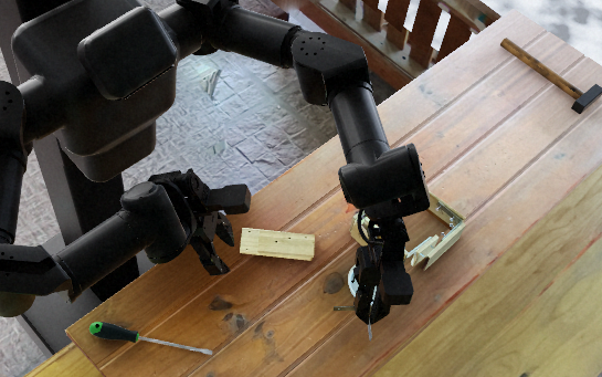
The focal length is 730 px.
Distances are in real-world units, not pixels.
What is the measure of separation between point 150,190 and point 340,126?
333mm

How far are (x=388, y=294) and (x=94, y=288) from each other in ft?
4.370

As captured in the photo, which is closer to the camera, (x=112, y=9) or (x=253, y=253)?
(x=112, y=9)

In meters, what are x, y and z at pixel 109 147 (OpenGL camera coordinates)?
(-0.382, 0.082, -1.446)

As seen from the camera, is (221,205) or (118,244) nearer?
(118,244)

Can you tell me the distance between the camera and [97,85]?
1218 mm

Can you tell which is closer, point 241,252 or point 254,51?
point 254,51

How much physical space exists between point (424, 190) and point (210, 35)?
0.539m

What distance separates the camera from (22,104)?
1.205 m

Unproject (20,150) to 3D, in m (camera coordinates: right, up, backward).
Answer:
(-0.471, 0.063, -1.206)

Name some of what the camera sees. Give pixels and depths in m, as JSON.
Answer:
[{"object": "drilled wooden board", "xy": [251, 244], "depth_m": 1.556}, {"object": "hammer", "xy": [579, 107], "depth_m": 1.861}]

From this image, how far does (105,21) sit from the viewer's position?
133.3 centimetres

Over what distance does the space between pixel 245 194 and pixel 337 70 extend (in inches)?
10.53

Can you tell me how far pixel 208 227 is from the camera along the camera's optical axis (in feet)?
4.445

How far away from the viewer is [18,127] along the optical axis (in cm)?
118.0

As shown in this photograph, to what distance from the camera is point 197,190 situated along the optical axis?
1.279 metres

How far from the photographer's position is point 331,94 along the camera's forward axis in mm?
1268

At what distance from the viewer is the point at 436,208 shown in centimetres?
160.2
